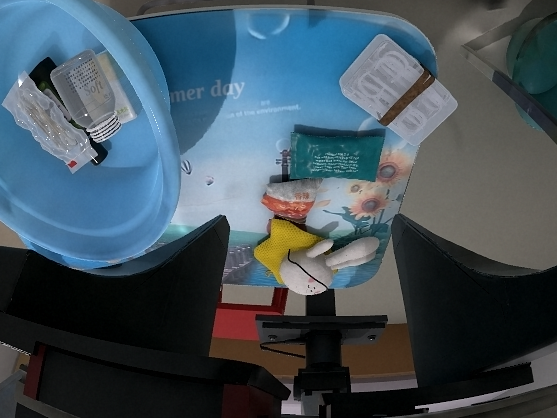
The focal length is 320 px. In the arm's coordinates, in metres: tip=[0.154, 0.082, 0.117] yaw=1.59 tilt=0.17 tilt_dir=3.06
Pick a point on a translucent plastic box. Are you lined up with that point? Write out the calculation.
Translucent plastic box: pixel (376, 63)
Going straight down, the gripper lands at: (307, 84)
Gap right in the picture ≈ 0.050 m
Gap up in the picture ≈ 0.028 m
Picture right, in the arm's axes = (cos(yaw), sin(yaw)) = (cos(1.59), sin(1.59)) = (-0.019, 1.000)
Picture up, in the arm's axes = (-sin(yaw), cos(yaw)) = (-1.000, -0.019)
Move = gap right × picture right + gap up × picture up = 0.050 × (-0.019, 1.000) + 0.028 × (-1.000, -0.019) = (-0.029, 0.049) m
New position = tip + move = (0.154, 0.082) + (-0.029, 0.049) = (0.125, 0.131) m
Length of the move = √((-0.029)² + 0.049²) = 0.057 m
Lined up (within 0.02 m)? 0.057 ≥ 0.02, so no
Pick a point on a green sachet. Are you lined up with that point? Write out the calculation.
Green sachet: pixel (335, 155)
Going straight down, the gripper lands at: (307, 84)
Gap right in the picture ≈ 0.023 m
Gap up in the picture ≈ -0.060 m
Picture right, in the arm's axes = (cos(yaw), sin(yaw)) = (cos(1.59), sin(1.59)) = (-0.019, 1.000)
Picture up, in the arm's axes = (-sin(yaw), cos(yaw)) = (-1.000, -0.019)
Move = gap right × picture right + gap up × picture up = 0.023 × (-0.019, 1.000) + (-0.060) × (-1.000, -0.019) = (0.060, 0.024) m
New position = tip + move = (0.154, 0.082) + (0.060, 0.024) = (0.214, 0.106) m
Length of the move = √(0.060² + 0.024²) = 0.065 m
Lined up (within 0.02 m)? 0.065 ≥ 0.02, so no
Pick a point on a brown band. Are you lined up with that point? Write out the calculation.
Brown band: pixel (399, 105)
Going straight down, the gripper lands at: (307, 84)
Gap right in the picture ≈ 0.071 m
Gap up in the picture ≈ -0.005 m
Picture right, in the arm's axes = (cos(yaw), sin(yaw)) = (cos(1.59), sin(1.59)) = (-0.019, 1.000)
Picture up, in the arm's axes = (-sin(yaw), cos(yaw)) = (-1.000, -0.019)
Move = gap right × picture right + gap up × picture up = 0.071 × (-0.019, 1.000) + (-0.005) × (-1.000, -0.019) = (0.004, 0.071) m
New position = tip + move = (0.154, 0.082) + (0.004, 0.071) = (0.158, 0.153) m
Length of the move = √(0.004² + 0.071²) = 0.071 m
Lined up (within 0.02 m)? 0.071 ≥ 0.02, so no
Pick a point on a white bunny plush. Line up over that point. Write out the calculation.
White bunny plush: pixel (291, 254)
Going straight down, the gripper lands at: (307, 84)
Gap right in the picture ≈ -0.023 m
Gap up in the picture ≈ -0.199 m
Picture right, in the arm's axes = (cos(yaw), sin(yaw)) = (cos(1.59), sin(1.59)) = (-0.019, 1.000)
Picture up, in the arm's axes = (-sin(yaw), cos(yaw)) = (-1.000, -0.019)
Move = gap right × picture right + gap up × picture up = -0.023 × (-0.019, 1.000) + (-0.199) × (-1.000, -0.019) = (0.199, -0.019) m
New position = tip + move = (0.154, 0.082) + (0.199, -0.019) = (0.353, 0.063) m
Length of the move = √(0.199² + (-0.019)²) = 0.200 m
Lined up already (within 0.02 m)? 0.200 ≥ 0.02, so no
